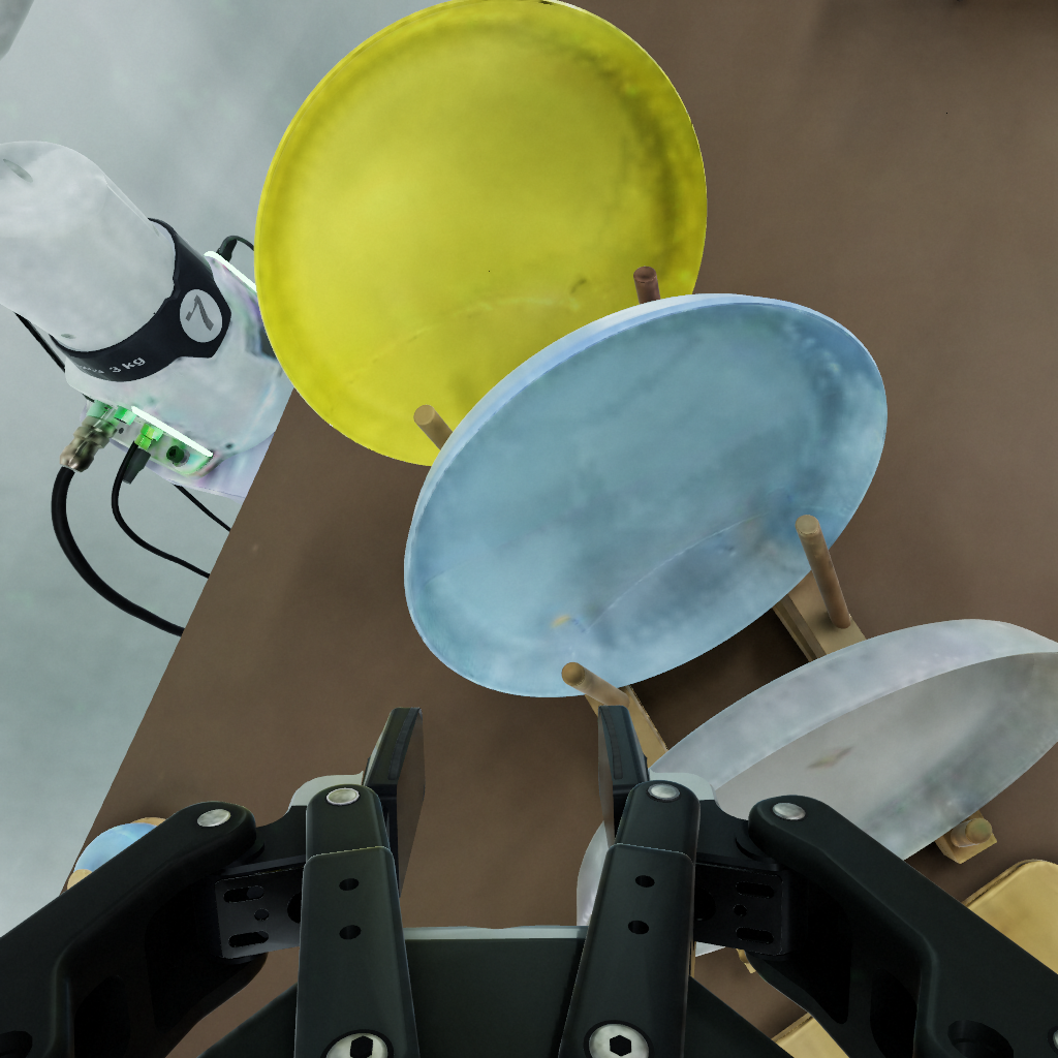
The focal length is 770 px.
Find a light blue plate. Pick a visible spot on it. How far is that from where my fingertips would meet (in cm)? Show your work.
Where the fingertips would meet: at (512, 745), depth: about 17.8 cm
Light blue plate: at (681, 413), depth: about 26.6 cm
Ahead = object depth - fingertip depth = 26.6 - 17.8 = 8.8 cm
Right of the fingertips: about 5.6 cm
Down from the fingertips: about -8.9 cm
Straight-line distance = sqrt(ahead^2 + right^2 + down^2) = sqrt(8.8^2 + 5.6^2 + (-8.9)^2) = 13.7 cm
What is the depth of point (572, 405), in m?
0.247
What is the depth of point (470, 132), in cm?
27.6
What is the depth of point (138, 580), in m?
1.118
